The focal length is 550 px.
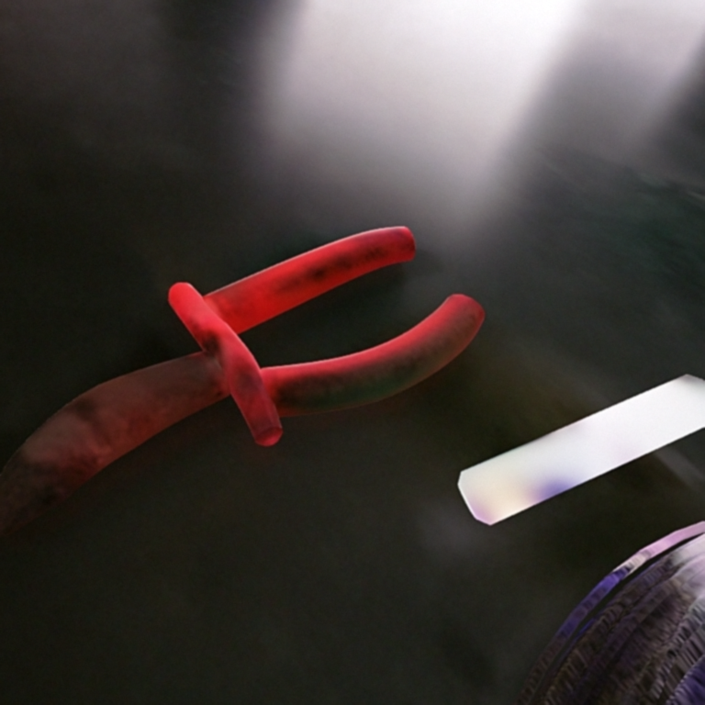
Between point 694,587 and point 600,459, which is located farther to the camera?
point 600,459

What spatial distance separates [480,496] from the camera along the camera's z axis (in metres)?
0.190

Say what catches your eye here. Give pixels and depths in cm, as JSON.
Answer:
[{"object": "red handled pliers", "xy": [112, 403], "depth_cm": 18.9}]

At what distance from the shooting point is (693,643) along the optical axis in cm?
15.7

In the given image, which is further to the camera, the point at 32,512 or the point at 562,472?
the point at 562,472

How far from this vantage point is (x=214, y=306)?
22.1 cm

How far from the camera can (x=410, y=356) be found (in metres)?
0.228

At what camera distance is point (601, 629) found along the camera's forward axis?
162 millimetres

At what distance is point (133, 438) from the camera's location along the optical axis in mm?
186

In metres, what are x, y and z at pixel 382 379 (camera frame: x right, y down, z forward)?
(0.012, 0.011, 0.219)

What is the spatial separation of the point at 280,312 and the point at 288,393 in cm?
4.9

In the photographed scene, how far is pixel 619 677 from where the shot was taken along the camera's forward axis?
0.494 ft

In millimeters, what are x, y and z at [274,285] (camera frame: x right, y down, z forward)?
(-33, -29, 235)

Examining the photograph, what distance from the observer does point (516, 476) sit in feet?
0.635

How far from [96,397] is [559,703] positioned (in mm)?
170

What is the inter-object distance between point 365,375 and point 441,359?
0.038 metres

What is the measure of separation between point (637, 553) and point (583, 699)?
0.220 ft

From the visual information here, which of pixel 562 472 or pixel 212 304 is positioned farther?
pixel 212 304
